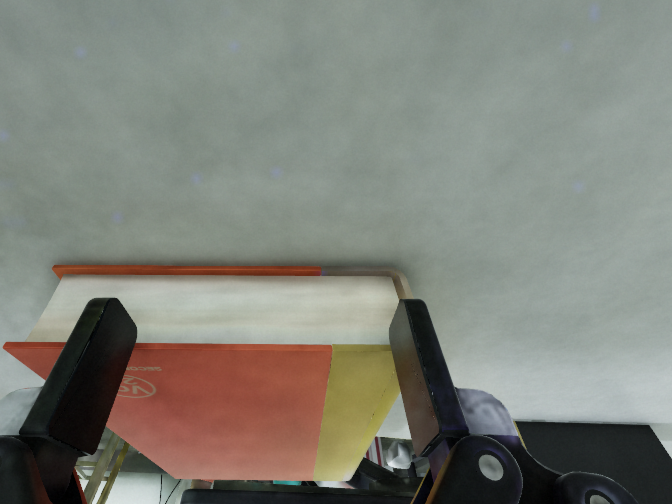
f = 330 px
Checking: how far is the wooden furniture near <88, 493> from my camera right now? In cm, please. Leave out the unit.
136.0
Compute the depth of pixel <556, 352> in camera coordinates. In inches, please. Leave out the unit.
8.9
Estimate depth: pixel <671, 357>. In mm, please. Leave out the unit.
239
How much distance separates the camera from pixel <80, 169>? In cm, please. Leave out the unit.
10.4
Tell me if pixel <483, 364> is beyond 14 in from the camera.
no
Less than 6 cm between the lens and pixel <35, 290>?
no
